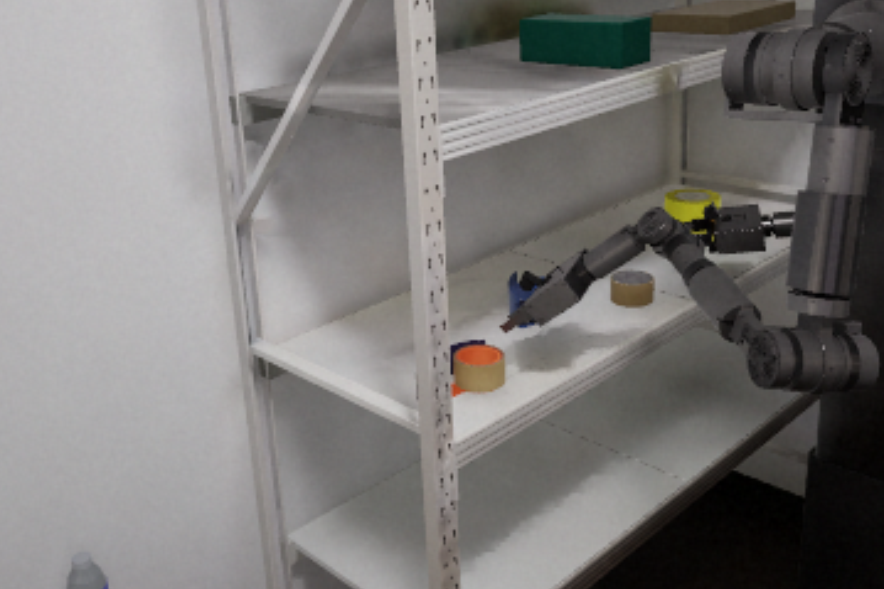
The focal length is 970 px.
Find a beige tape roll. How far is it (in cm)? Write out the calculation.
Position in the image: (476, 375)
Endpoints: (453, 368), (504, 368)
Apparent size = 504 - 453 = 51 px
True size ≈ 8.5 cm
Depth = focal length * true size / apparent size = 970 * 8.5 / 51 = 161.7 cm
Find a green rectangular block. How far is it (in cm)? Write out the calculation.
Position in the image: (604, 38)
Endpoints: (519, 38), (649, 43)
Apparent size = sqrt((649 - 519)^2 + (43 - 38)^2) = 130 px
True size ≈ 23.6 cm
Depth = focal length * true size / apparent size = 970 * 23.6 / 130 = 176.1 cm
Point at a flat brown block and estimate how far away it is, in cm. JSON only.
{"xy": [767, 13], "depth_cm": 206.1}
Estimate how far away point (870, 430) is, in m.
1.643
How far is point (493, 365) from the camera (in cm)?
157.8
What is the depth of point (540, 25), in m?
1.748
